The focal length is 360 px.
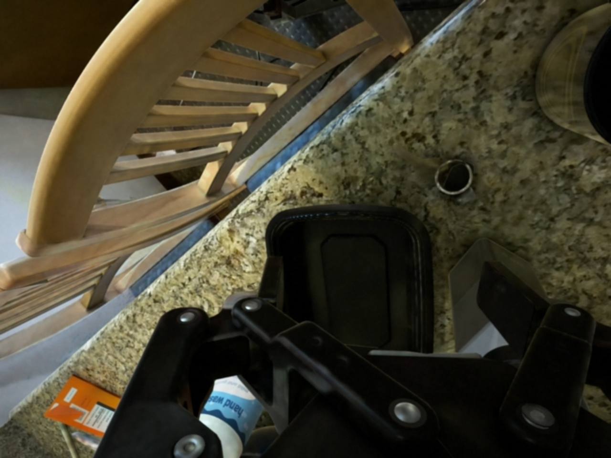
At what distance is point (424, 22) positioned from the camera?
108.7 centimetres

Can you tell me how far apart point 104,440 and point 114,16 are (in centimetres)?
150.5

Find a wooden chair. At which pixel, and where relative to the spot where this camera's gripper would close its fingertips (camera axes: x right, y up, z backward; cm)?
(128, 62), offset (-17.7, 15.2, -12.1)

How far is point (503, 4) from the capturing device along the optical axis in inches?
10.05

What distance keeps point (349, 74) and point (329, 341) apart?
23.98 inches

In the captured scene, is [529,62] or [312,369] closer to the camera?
[312,369]

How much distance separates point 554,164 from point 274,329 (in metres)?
0.286

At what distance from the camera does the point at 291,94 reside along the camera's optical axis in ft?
1.933

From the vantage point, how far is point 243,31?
1.071 feet

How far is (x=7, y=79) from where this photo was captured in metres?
1.118

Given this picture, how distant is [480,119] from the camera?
28.7cm

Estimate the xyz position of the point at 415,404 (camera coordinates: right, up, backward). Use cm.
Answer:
(2.2, -3.5, -7.1)

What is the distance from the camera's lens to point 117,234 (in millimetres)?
518

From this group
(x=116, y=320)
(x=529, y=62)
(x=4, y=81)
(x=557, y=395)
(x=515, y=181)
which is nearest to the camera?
(x=557, y=395)

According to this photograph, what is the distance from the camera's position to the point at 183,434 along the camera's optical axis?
0.069 meters

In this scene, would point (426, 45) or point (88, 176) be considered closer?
point (426, 45)

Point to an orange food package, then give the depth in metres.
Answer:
(96,403), 0.591 metres

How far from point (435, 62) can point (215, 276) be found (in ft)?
1.051

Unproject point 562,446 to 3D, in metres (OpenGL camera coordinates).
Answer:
(0.046, -0.039, -0.064)
